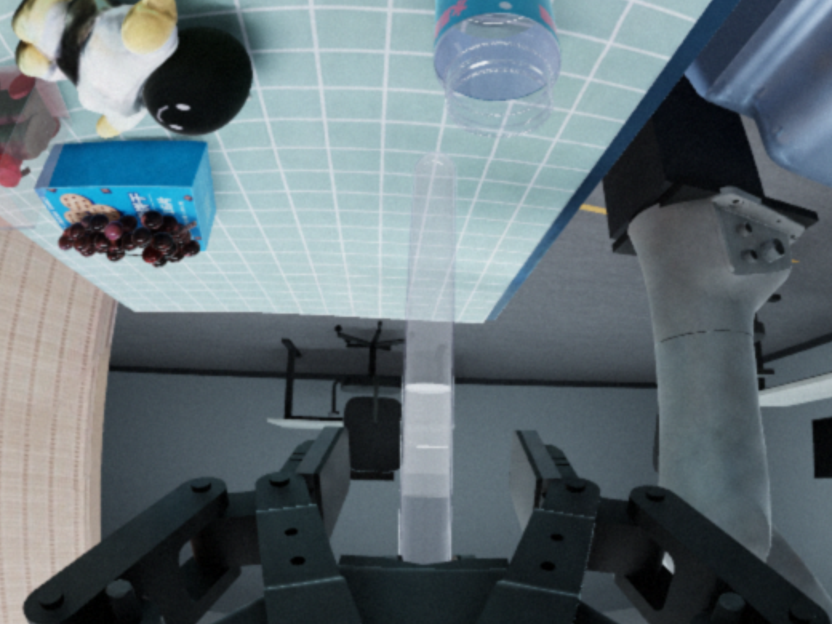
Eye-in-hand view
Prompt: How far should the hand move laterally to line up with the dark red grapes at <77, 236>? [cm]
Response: Best guess: 34.0 cm to the left.

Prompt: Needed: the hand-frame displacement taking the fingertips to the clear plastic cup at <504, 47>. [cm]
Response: 3.2 cm to the right, 15.9 cm up and 7.4 cm forward, gripper frame.

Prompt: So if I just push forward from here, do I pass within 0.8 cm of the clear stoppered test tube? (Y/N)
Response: N.

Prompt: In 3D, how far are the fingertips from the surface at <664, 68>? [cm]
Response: The fingertips are 31.8 cm from the surface at <664, 68>.

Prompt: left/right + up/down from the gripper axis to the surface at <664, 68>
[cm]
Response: In the tool frame, pointing the fingers straight at the surface at <664, 68> calls for a shift of 16.4 cm to the right and 20.5 cm up.

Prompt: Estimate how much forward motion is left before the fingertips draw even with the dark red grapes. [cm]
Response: 24.4 cm in the pointing direction.

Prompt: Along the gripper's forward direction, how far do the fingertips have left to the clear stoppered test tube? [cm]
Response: The clear stoppered test tube is 2.2 cm ahead.

